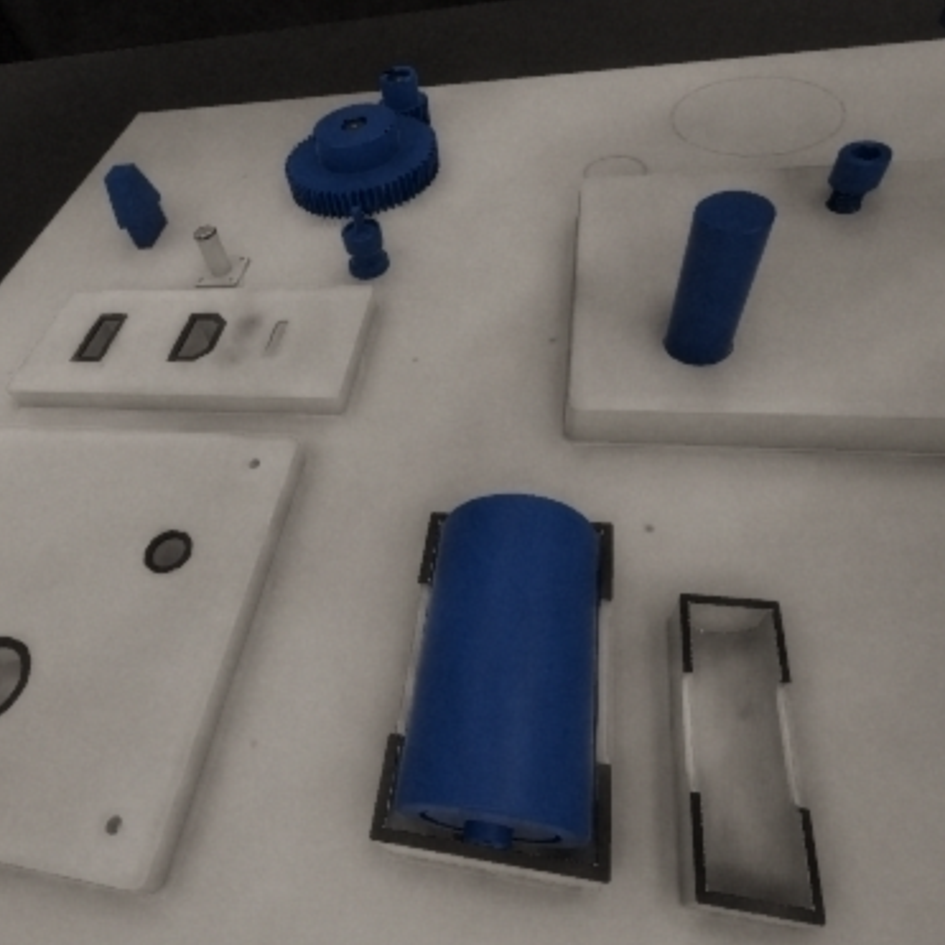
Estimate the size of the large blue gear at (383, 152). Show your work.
Physical size ~ 6.2 cm
Endpoints: (288, 184), (435, 135)
Size in pixels = sqrt((435 - 288)**2 + (184 - 135)**2) = 155 px
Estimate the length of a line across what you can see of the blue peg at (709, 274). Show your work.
Physical size ~ 1.7 cm
Endpoints: (680, 265), (751, 289)
Size in pixels = sqrt((751 - 680)**2 + (289 - 265)**2) = 75 px
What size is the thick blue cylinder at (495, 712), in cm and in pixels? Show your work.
Physical size ~ 6.1 cm
Endpoints: (492, 845), (500, 494)
Size in pixels = sqrt((500 - 492)**2 + (845 - 494)**2) = 351 px
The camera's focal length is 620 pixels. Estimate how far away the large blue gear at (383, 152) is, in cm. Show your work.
Depth = focal length * physical size / size in pixels = 620 * 6.2 / 155 = 24.8 cm
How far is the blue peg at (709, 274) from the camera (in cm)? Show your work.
Depth = focal length * physical size / size in pixels = 620 * 1.7 / 75 = 14.1 cm
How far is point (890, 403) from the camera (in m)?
0.143
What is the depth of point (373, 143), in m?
0.236
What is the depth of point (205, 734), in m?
0.133
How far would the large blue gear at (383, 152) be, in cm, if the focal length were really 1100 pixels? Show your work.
Depth = focal length * physical size / size in pixels = 1100 * 6.2 / 155 = 44.0 cm
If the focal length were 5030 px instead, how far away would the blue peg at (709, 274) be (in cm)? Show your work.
Depth = focal length * physical size / size in pixels = 5030 * 1.7 / 75 = 114.0 cm
